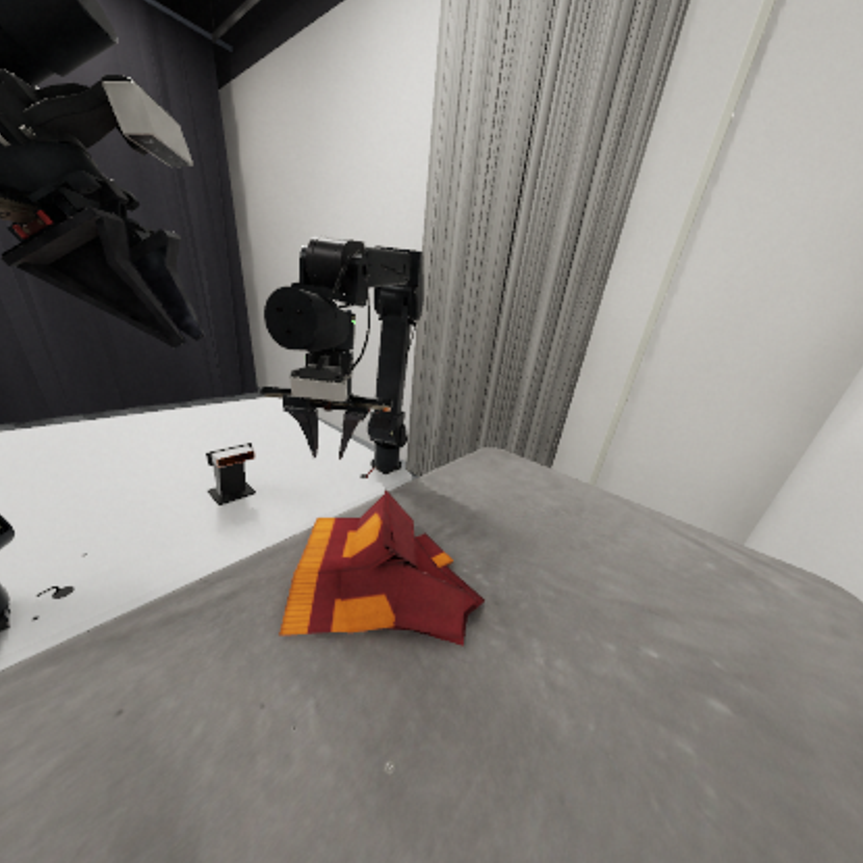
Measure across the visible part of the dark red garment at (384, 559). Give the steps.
Real size ≈ 21.4 cm
Edges: (381, 627), (388, 491)
Apparent size = √((388 − 381)² + (627 − 491)²) = 136 px
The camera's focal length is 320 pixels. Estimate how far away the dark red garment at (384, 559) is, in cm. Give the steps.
Distance = focal length × real size / apparent size = 320 × 21.4 / 136 = 50.4 cm
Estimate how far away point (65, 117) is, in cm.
19.0
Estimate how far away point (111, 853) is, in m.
0.228
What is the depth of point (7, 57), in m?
0.177
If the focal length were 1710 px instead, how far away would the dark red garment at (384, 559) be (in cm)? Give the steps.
Distance = focal length × real size / apparent size = 1710 × 21.4 / 136 = 269.1 cm
